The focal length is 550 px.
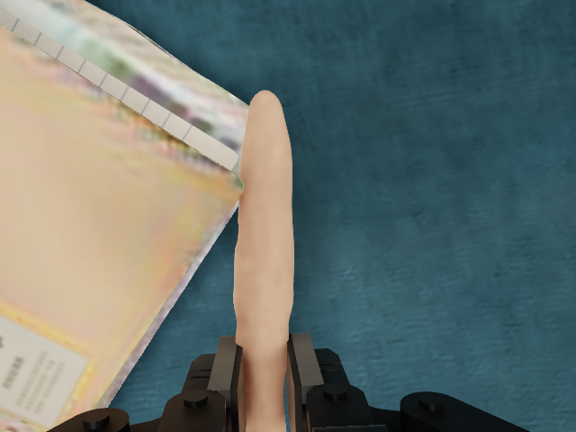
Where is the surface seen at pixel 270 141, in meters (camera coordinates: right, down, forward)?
(-0.004, -0.018, 0.135)

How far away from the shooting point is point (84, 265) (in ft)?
0.53

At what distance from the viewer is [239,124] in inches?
7.06

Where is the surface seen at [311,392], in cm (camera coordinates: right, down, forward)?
(0.5, 3.7, 11.3)

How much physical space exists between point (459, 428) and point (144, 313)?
10.2 cm

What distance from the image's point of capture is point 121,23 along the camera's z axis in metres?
0.17

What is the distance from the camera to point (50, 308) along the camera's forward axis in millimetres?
170

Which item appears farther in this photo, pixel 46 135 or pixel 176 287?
pixel 176 287

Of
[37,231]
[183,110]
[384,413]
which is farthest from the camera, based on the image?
[183,110]

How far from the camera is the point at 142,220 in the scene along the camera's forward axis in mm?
148

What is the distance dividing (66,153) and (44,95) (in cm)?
1.5

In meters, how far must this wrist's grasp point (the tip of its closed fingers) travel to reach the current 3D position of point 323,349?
0.02

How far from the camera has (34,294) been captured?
0.17m

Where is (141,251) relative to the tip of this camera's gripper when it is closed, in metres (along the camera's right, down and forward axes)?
(-0.035, -0.034, 0.005)

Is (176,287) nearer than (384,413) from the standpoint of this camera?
No

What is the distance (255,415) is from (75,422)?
54 mm

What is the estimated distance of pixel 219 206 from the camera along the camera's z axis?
0.14 meters

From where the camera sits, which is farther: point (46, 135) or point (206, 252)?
point (206, 252)

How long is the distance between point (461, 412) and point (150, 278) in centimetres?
9.3

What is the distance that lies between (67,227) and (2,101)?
37mm

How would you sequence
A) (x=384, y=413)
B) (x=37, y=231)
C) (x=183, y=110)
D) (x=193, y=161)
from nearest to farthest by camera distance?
(x=384, y=413), (x=193, y=161), (x=37, y=231), (x=183, y=110)

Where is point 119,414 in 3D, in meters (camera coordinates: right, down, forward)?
(-0.033, 0.039, 0.107)

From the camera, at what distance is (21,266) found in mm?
163

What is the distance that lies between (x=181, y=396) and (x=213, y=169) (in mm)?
53

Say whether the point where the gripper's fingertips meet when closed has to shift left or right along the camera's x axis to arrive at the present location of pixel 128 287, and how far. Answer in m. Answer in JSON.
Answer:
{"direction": "left", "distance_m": 0.041}

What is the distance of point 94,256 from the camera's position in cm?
15.8

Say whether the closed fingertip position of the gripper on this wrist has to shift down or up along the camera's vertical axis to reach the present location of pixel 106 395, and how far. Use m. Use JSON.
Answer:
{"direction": "down", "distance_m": 0.021}
